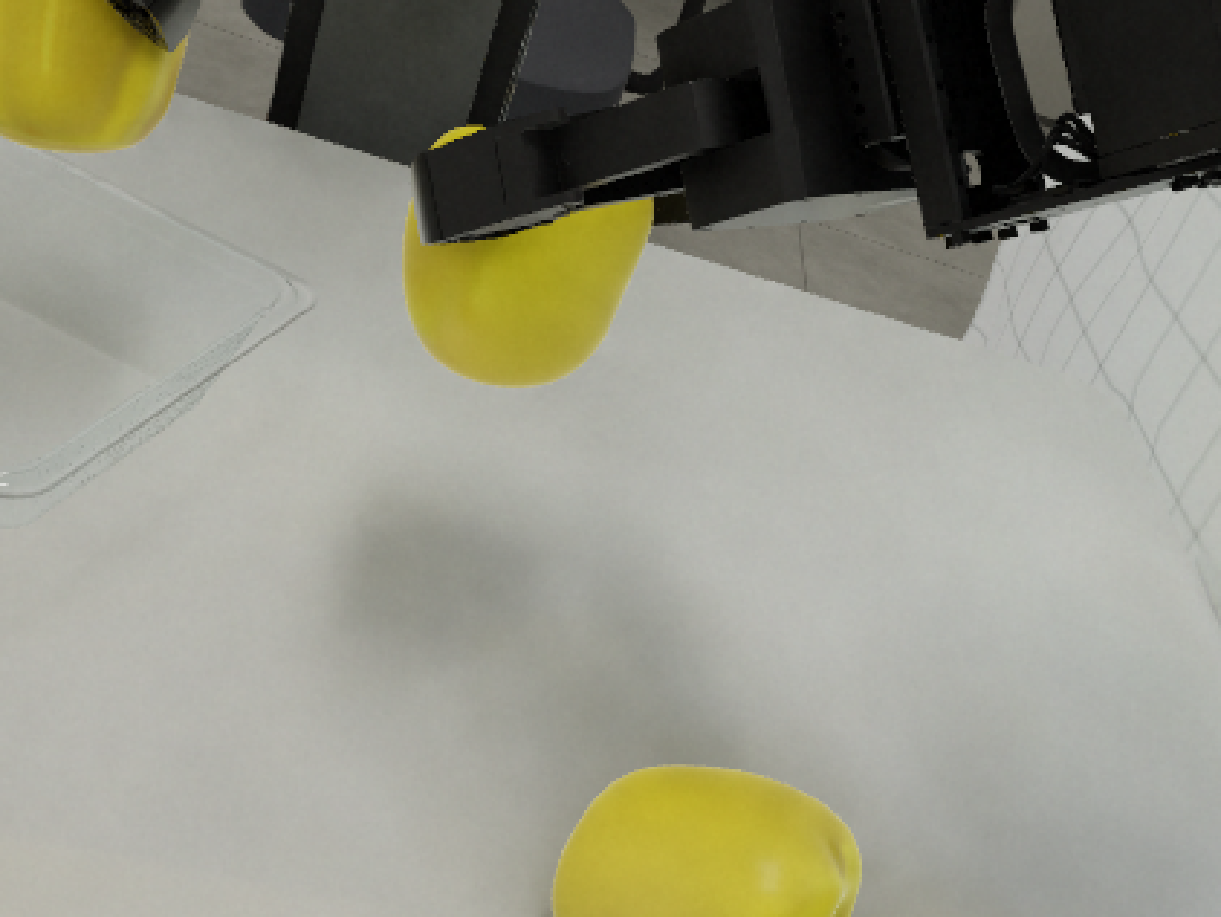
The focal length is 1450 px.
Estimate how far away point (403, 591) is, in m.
0.550
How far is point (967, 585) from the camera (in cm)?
68.1
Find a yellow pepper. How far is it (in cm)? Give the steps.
Position in the image: (690, 886)
Endpoints: (553, 905), (853, 905)
Size in the image = 853 - 553 = 300 px
Real size: about 8.9 cm
Depth = focal length * real size / size in the image = 1450 * 8.9 / 300 = 43.0 cm
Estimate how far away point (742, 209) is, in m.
0.376
